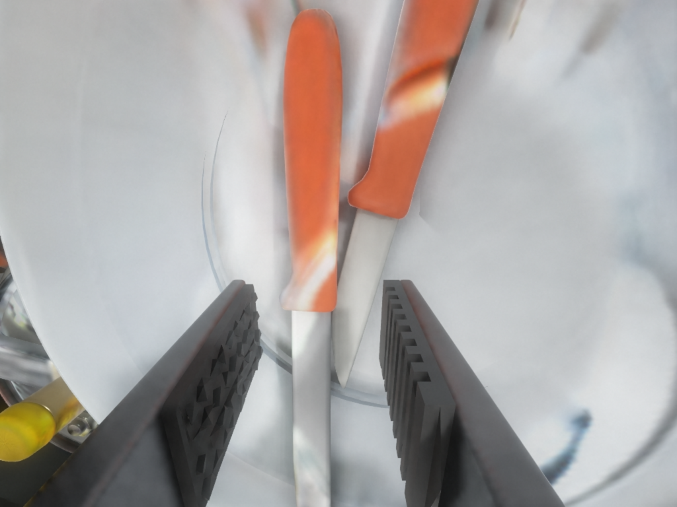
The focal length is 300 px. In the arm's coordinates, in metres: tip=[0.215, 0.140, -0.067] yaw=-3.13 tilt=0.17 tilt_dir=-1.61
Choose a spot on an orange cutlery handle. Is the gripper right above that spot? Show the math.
Orange cutlery handle: pixel (416, 100)
Where the gripper would land: (324, 306)
Offset right in the image ≈ 0.025 m
Offset up in the image ≈ 0.058 m
Image right, in the arm's axes = (cos(yaw), sin(yaw)) = (cos(-3.13), sin(-3.13)) = (-1.000, -0.012)
Image up, in the arm's axes = (-sin(yaw), cos(yaw)) = (0.012, -1.000)
Move = offset right · image right + offset up · image up = 0.025 · (-1.000, -0.012) + 0.058 · (0.012, -1.000) = (-0.024, -0.058) m
Target = tip + move = (0.215, 0.140) + (-0.024, -0.058) = (0.191, 0.082) m
Distance to move = √((-0.024)² + (-0.058)²) = 0.063 m
Lined up (within 0.02 m)? 0.063 ≥ 0.02, so no
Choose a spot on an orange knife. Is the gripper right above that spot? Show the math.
Orange knife: pixel (324, 105)
Where the gripper would land: (324, 306)
Offset right in the image ≈ 0.000 m
Offset up in the image ≈ 0.057 m
Image right, in the arm's axes = (cos(yaw), sin(yaw)) = (cos(-3.13), sin(-3.13)) = (-1.000, -0.012)
Image up, in the arm's axes = (-sin(yaw), cos(yaw)) = (0.012, -1.000)
Move = offset right · image right + offset up · image up = 0.000 · (-1.000, -0.012) + 0.057 · (0.012, -1.000) = (0.001, -0.057) m
Target = tip + move = (0.215, 0.140) + (0.001, -0.057) = (0.216, 0.083) m
Distance to move = √(0.001² + (-0.057)²) = 0.057 m
Lined up (within 0.02 m)? 0.057 ≥ 0.02, so no
